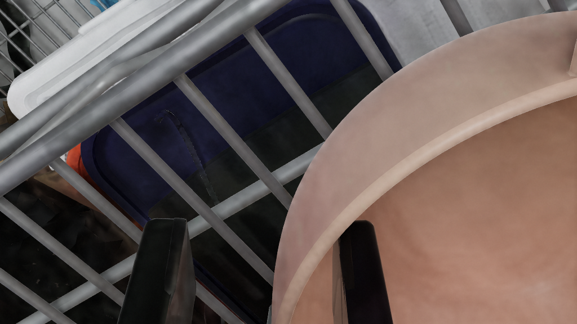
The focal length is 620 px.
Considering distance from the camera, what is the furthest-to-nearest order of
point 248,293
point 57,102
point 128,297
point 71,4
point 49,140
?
point 71,4 > point 248,293 > point 57,102 > point 49,140 > point 128,297

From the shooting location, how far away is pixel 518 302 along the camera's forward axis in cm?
18.0

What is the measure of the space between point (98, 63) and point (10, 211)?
4.5 centimetres

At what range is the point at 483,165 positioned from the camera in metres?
0.158

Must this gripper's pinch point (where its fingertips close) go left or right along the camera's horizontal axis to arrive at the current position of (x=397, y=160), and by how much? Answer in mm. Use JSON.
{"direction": "right", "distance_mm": 21}

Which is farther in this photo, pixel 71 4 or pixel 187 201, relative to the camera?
pixel 71 4

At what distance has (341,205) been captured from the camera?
0.098m

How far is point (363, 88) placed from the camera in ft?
1.817

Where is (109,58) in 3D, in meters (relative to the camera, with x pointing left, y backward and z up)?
(0.047, -0.161, 0.027)

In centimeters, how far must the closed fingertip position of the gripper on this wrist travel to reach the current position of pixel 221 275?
57.9

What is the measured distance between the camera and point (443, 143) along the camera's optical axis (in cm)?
8.9

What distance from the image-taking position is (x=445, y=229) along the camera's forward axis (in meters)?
0.169

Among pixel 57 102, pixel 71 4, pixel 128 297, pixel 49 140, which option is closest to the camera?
pixel 128 297

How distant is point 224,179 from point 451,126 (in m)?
0.522

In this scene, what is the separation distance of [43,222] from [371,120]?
0.558 metres

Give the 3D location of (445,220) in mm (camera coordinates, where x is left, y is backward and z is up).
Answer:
(-43, -167, -16)

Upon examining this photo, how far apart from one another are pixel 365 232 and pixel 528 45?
4.1 centimetres

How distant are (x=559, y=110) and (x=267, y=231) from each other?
51.5 centimetres

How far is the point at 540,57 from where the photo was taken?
9.3 cm

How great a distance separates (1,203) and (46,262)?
0.499 m

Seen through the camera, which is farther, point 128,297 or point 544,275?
point 544,275

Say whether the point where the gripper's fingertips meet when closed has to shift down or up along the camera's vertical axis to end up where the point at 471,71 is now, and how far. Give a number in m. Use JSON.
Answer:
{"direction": "up", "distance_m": 0.033}

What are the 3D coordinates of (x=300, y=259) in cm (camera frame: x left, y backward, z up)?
(-0.2, -10.4, -1.6)

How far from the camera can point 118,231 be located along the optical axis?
0.651 m

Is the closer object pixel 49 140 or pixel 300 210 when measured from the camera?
pixel 300 210

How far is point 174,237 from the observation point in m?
0.109

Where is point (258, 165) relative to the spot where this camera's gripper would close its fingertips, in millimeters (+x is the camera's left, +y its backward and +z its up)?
(2, -37, 18)
